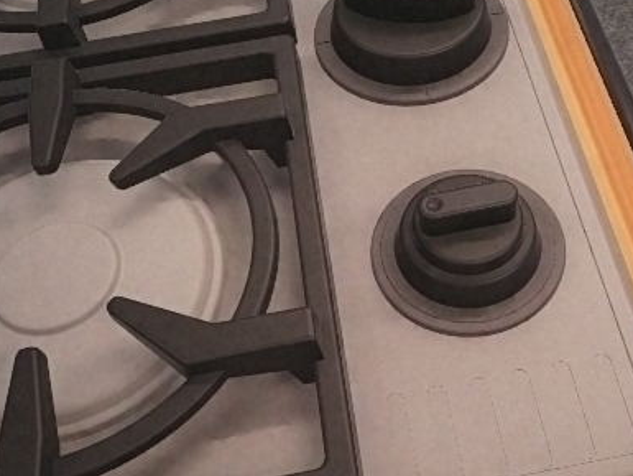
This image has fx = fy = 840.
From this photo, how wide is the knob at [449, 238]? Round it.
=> ~0.04 m
